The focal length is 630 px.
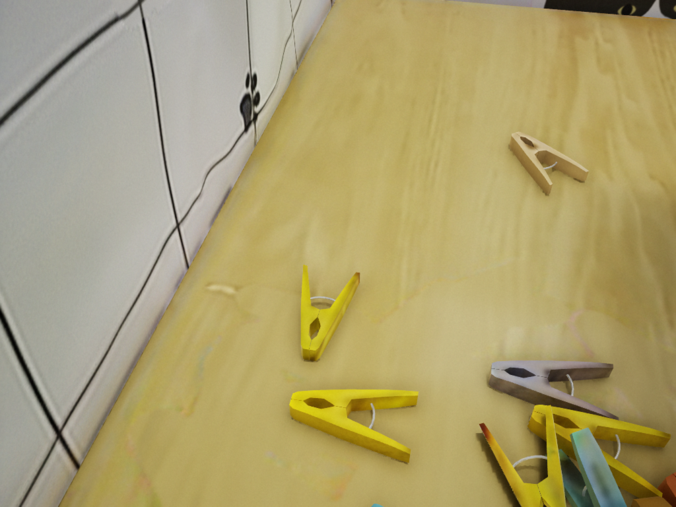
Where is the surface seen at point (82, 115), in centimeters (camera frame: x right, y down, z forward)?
(-8.9, -4.8, 21.9)

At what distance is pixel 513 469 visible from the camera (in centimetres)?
24.7

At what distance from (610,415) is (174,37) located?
9.78 inches

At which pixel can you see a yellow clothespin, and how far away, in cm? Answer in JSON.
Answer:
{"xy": [312, 318], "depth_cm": 30.3}

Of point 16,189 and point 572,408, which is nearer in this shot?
point 16,189

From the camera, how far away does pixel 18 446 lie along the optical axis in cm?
22.0

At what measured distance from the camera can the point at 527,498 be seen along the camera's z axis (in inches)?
9.41

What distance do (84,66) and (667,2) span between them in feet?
1.751

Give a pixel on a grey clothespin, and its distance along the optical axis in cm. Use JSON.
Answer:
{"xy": [535, 380], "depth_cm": 27.7}

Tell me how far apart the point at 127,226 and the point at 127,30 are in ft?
0.266

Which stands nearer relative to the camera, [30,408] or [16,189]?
[16,189]

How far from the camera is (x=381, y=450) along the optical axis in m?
0.261

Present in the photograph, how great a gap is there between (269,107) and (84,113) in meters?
0.234

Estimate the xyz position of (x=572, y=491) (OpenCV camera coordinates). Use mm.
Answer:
(92, 93, 247)

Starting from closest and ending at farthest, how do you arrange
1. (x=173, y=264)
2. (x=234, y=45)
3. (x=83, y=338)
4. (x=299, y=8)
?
1. (x=83, y=338)
2. (x=173, y=264)
3. (x=234, y=45)
4. (x=299, y=8)

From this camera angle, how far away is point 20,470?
0.223 m

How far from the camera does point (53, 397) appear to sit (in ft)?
0.776

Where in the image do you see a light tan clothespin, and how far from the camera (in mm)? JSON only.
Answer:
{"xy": [530, 154], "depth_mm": 398}

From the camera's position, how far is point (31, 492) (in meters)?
0.233

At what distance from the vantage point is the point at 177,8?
10.82 inches
